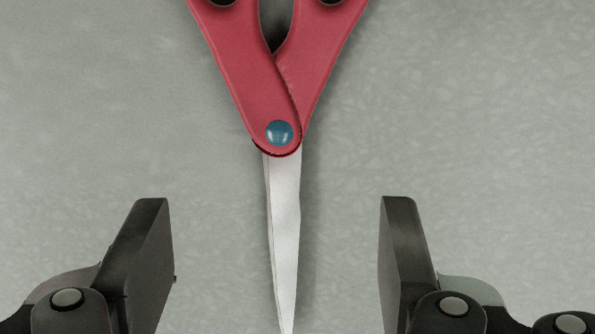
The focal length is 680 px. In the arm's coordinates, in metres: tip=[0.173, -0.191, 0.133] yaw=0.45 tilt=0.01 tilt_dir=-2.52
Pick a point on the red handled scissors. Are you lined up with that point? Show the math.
Red handled scissors: at (266, 79)
Spot straight below the gripper: (287, 124)
Offset right in the image ~ -0.006 m
Offset up in the image ~ 0.015 m
Image right, in the arm's axes = (cos(yaw), sin(yaw)) = (cos(0.45), sin(0.45)) = (0.900, 0.435)
Image up, in the arm's axes = (-sin(yaw), cos(yaw)) = (-0.435, 0.900)
Move = offset right * image right + offset up * image up = -0.006 * (0.900, 0.435) + 0.015 * (-0.435, 0.900) = (-0.012, 0.011) m
Target = tip + move = (0.173, -0.191) + (-0.012, 0.011) = (0.161, -0.180) m
Length of the move = sqrt((-0.012)**2 + 0.011**2) = 0.016 m
Lined up (within 0.02 m)? 0.016 < 0.02, so yes
